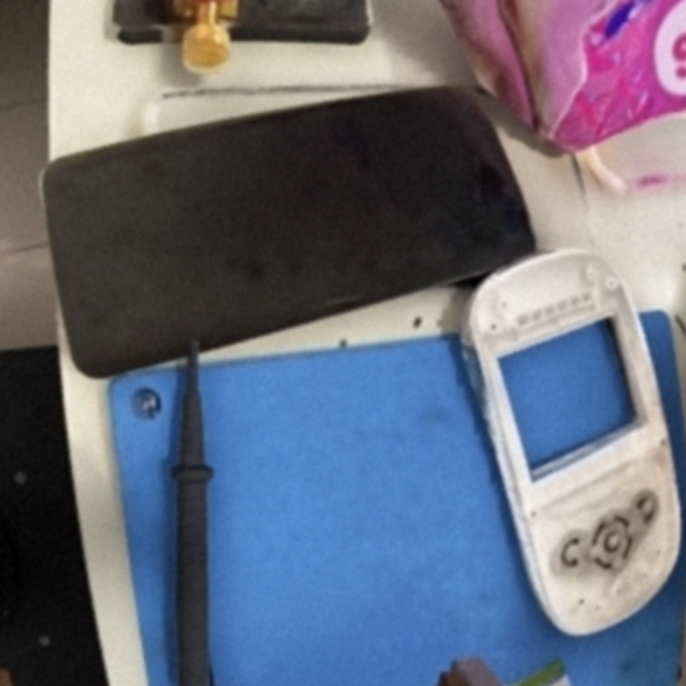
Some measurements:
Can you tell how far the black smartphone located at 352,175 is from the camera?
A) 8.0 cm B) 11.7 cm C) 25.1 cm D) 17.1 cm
D) 17.1 cm
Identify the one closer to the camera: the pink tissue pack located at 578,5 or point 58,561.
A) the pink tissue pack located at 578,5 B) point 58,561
A) the pink tissue pack located at 578,5
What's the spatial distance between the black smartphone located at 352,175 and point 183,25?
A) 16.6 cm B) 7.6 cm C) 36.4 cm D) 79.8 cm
B) 7.6 cm
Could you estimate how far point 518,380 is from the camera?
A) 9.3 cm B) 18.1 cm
B) 18.1 cm
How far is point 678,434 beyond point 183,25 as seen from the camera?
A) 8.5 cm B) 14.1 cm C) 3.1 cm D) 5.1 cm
C) 3.1 cm
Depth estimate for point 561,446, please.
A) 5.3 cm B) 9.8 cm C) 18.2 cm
C) 18.2 cm
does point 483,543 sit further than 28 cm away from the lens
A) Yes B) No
B) No
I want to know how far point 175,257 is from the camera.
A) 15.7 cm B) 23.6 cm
A) 15.7 cm
